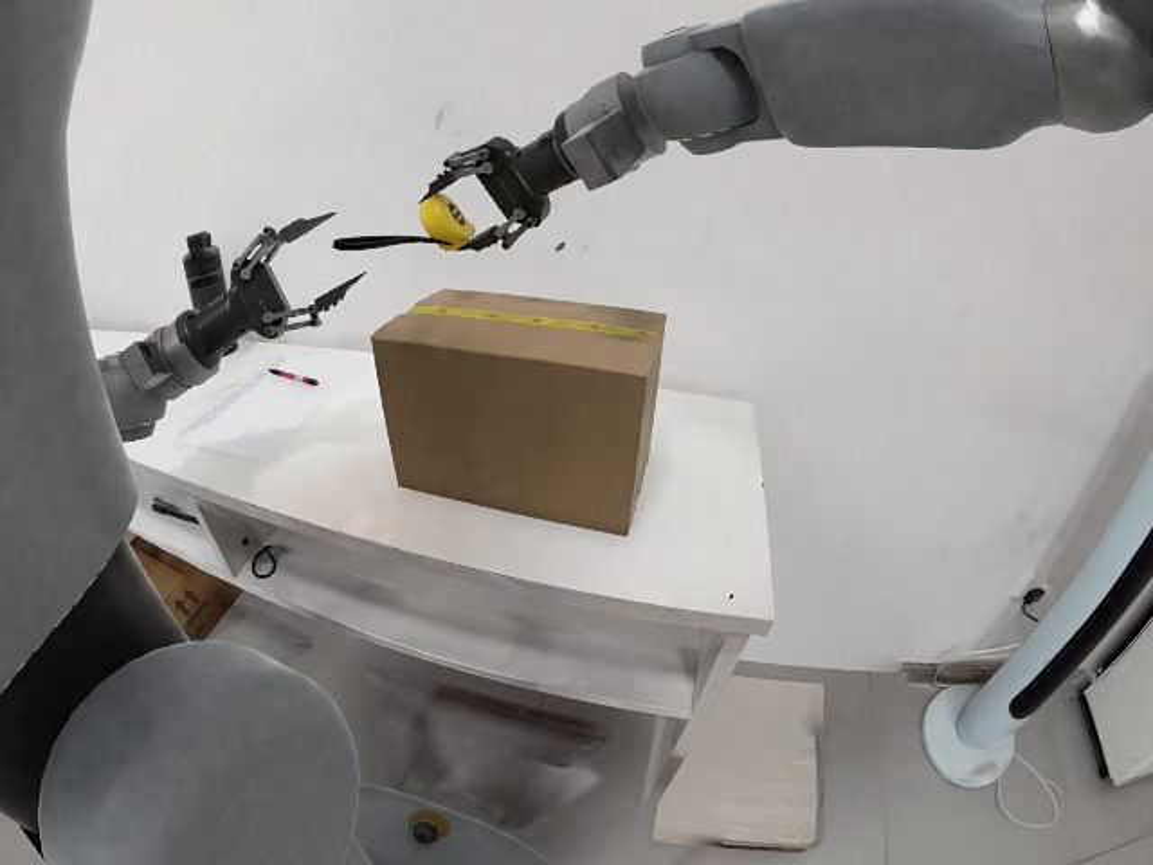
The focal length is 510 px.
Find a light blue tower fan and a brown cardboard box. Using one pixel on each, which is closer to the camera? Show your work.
Light blue tower fan: at (1044, 658), depth ≈ 64.2 cm
Brown cardboard box: at (463, 386), depth ≈ 45.4 cm
Compare the depths: 45.4 < 64.2
Closer to the camera: brown cardboard box
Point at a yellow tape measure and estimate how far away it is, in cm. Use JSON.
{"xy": [442, 229], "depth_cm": 46.2}
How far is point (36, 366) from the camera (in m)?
0.07
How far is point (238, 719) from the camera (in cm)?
10.7
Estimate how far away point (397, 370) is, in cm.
46.5
